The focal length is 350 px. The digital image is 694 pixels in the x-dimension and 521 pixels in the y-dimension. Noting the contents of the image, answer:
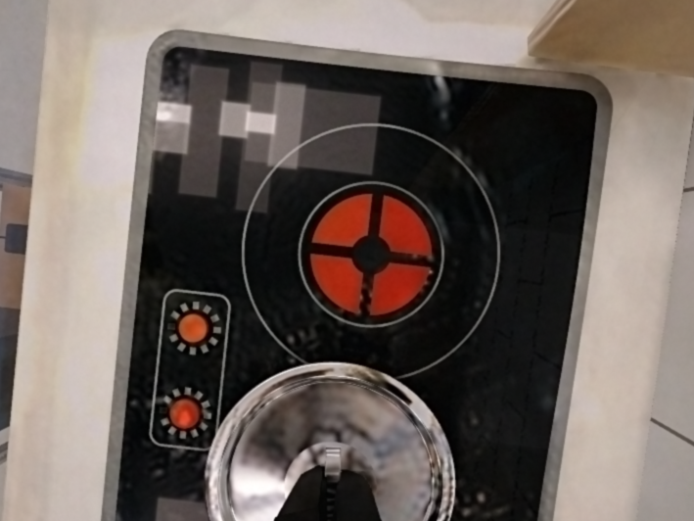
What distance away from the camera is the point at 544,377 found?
0.14m

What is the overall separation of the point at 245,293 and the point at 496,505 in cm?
14.1

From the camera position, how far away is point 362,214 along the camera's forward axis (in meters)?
0.15

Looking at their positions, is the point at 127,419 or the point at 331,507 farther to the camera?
the point at 127,419

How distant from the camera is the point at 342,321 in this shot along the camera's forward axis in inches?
5.83

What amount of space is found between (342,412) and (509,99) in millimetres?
145

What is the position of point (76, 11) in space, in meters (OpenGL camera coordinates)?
(-0.115, 0.106, -0.153)

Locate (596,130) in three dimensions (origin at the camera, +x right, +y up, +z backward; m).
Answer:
(0.103, 0.054, -0.142)

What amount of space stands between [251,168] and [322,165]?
30 millimetres

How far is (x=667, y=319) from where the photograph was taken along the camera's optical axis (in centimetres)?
14.6

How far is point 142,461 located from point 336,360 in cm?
9.4

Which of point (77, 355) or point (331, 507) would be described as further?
point (77, 355)

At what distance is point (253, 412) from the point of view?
5.51 inches

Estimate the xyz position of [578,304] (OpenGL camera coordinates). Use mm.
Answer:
(97, -18, -144)

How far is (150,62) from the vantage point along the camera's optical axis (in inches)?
5.83

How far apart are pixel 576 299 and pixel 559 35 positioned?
0.10 meters

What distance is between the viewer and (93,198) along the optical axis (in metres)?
0.15

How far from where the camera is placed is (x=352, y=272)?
147 millimetres

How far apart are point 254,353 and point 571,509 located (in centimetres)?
15.5

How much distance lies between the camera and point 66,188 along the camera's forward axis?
0.509 feet
